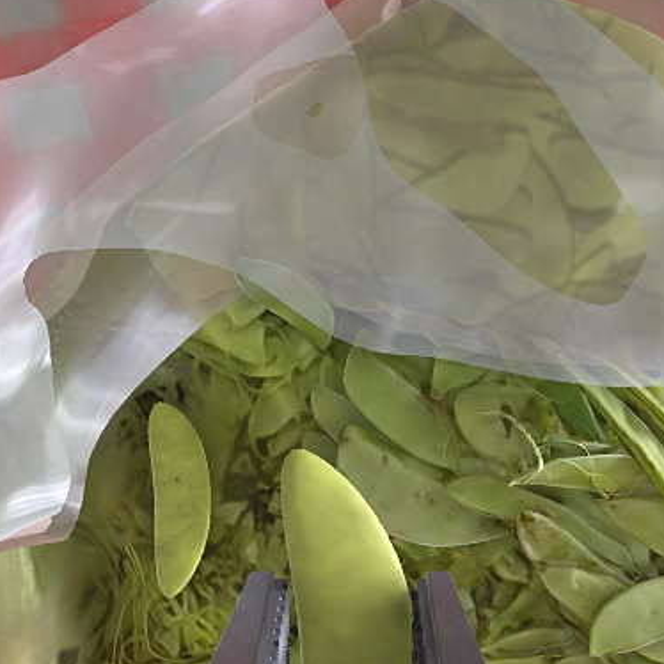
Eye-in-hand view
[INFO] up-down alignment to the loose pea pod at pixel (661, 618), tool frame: 8.4 centimetres down
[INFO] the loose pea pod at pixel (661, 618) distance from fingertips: 21.7 centimetres
